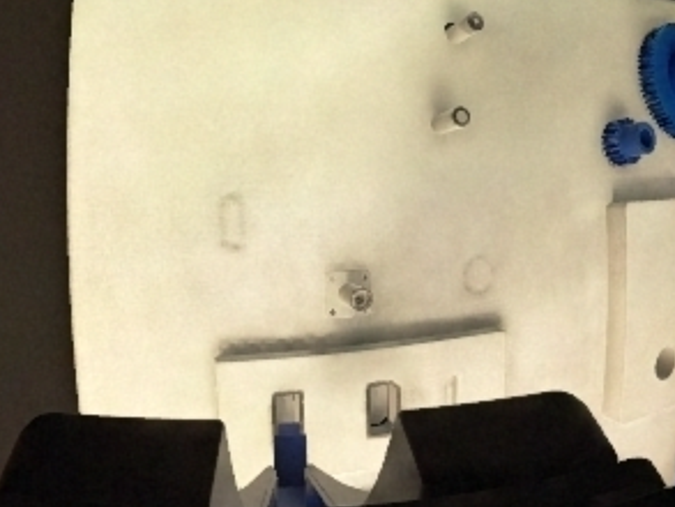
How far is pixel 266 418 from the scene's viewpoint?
197mm

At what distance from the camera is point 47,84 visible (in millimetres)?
182

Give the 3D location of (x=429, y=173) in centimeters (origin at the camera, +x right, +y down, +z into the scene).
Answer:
(3.7, -3.1, 22.0)

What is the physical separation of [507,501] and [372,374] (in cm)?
16.9

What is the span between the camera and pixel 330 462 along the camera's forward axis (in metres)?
0.205

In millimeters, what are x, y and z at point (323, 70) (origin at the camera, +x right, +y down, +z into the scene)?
(-5, -69, 205)

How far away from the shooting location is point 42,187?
0.184 m

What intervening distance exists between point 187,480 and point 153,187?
0.161 metres

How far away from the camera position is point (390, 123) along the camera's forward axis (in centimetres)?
21.4

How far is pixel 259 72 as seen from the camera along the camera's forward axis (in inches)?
7.80

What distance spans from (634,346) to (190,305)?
0.200 metres

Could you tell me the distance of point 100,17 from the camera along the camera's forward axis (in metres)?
0.180

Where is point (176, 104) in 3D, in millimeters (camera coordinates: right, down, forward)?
(-58, -53, 190)

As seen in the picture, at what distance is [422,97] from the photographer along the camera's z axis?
21.7 cm

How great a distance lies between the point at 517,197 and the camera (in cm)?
23.2
